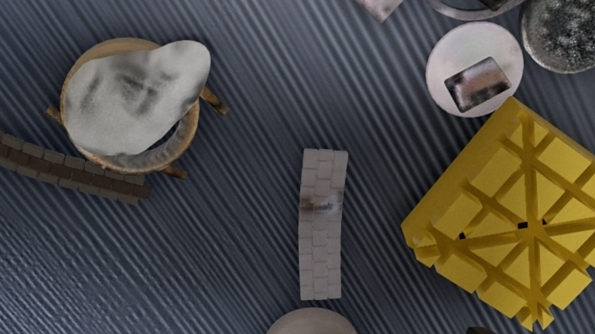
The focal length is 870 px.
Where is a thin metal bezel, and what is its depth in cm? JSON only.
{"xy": [446, 10], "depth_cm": 23.3}
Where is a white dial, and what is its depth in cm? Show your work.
Position in the image: (477, 39)
Edges: (438, 105), (510, 33)
Size in pixels = sqrt((510 - 438)^2 + (105 - 33)^2) = 102 px
Physical size: about 2.7 cm
Depth = focal length * physical size / size in pixels = 870 * 2.7 / 102 = 23.0 cm
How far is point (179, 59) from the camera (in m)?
0.230
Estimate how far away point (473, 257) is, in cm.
25.9
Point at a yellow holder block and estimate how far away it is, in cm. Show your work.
Position in the image: (480, 236)
Edges: (468, 292), (586, 149)
Size in pixels = sqrt((586 - 468)^2 + (292 - 149)^2) = 185 px
Physical size: about 5.1 cm
Depth = focal length * physical size / size in pixels = 870 * 5.1 / 185 = 24.0 cm
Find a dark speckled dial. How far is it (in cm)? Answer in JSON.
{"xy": [569, 38], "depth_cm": 23.4}
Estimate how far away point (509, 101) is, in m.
0.245
